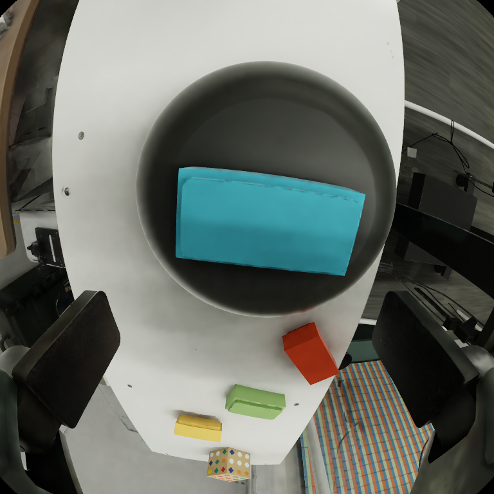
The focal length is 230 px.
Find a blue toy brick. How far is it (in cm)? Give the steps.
Pixel: (229, 208)
Opposite edges: (262, 267), (272, 174)
Apparent size = √((272 − 262)² + (267 − 174)²) = 94 px
True size ≈ 3.0 cm
Depth = focal length × true size ÷ apparent size = 230 × 3.0 ÷ 94 = 7.3 cm
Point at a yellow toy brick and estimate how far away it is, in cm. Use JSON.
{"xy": [192, 426], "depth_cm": 24.2}
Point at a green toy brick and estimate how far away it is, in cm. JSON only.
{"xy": [253, 399], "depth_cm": 22.0}
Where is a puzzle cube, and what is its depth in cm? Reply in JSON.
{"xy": [237, 463], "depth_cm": 28.8}
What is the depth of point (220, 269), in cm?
10.5
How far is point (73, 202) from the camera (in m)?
0.162
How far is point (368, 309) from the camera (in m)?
1.196
